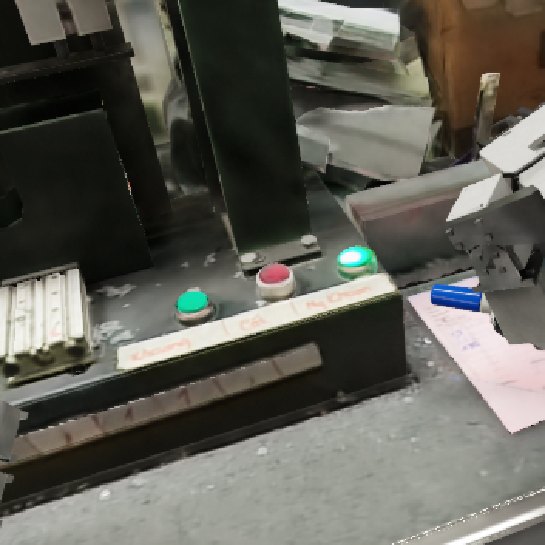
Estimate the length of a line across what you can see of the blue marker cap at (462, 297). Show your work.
Actual size ≈ 3.3 cm
Opposite edges: (431, 294), (480, 300)
Apparent size = √((480 − 431)² + (300 − 294)²) = 49 px
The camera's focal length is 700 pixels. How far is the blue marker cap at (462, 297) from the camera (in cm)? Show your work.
Depth = focal length × actual size ÷ apparent size = 700 × 3.3 ÷ 49 = 47.1 cm
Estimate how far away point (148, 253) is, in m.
0.537
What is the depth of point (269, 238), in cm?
53.9
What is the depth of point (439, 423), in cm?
49.7
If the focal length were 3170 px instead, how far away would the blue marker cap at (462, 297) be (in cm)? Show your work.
Depth = focal length × actual size ÷ apparent size = 3170 × 3.3 ÷ 49 = 213.5 cm
